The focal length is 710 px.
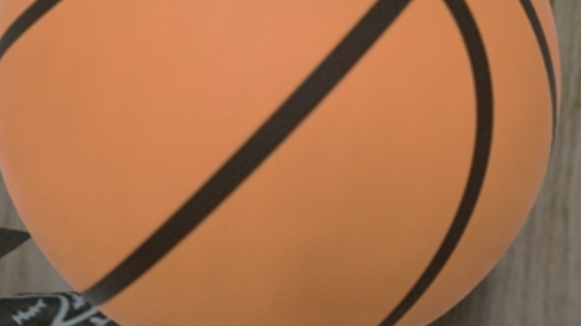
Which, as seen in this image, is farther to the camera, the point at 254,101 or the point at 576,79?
the point at 576,79

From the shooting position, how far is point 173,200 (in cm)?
10.2

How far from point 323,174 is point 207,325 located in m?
0.04

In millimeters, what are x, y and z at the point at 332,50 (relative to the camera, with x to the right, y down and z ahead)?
(6, -15, 97)

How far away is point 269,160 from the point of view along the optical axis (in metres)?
0.10

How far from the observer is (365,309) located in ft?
0.38

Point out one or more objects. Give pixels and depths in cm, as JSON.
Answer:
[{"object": "orange ball", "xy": [342, 175], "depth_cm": 10.0}]

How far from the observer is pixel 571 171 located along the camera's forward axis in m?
0.21

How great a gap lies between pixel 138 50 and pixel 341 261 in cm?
4.2

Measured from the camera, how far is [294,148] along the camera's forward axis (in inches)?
3.85

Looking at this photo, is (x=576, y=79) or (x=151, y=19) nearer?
(x=151, y=19)

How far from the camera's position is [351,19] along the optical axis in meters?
0.10

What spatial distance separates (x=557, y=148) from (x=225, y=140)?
148 millimetres

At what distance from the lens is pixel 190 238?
0.10 metres

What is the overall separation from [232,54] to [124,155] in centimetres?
2.2

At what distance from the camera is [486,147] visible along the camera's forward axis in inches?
4.28

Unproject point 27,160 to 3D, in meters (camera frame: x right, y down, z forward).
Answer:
(-0.043, 0.000, 0.114)
